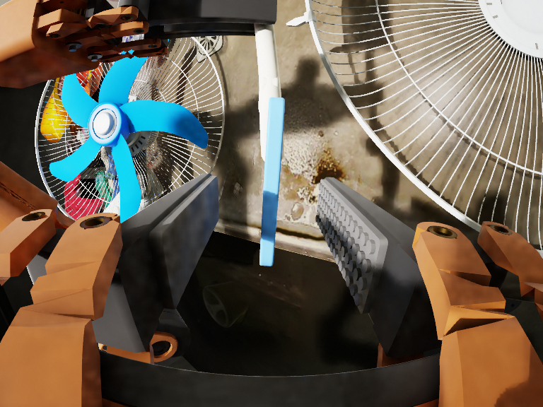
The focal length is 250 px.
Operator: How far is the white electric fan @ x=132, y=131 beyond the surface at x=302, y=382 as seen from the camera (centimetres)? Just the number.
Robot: 36.7
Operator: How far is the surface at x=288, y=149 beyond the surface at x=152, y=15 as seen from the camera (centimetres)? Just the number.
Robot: 23.7
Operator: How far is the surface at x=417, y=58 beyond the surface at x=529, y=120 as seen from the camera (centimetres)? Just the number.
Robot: 6.1
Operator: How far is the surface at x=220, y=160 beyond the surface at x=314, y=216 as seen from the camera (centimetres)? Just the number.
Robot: 11.3
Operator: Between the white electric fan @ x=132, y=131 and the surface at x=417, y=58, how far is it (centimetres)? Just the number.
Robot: 43.4
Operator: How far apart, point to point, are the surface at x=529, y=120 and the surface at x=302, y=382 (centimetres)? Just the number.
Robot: 27.3
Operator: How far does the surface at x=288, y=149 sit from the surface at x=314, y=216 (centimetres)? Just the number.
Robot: 9.5
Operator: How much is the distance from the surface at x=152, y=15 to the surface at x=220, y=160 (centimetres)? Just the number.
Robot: 34.0
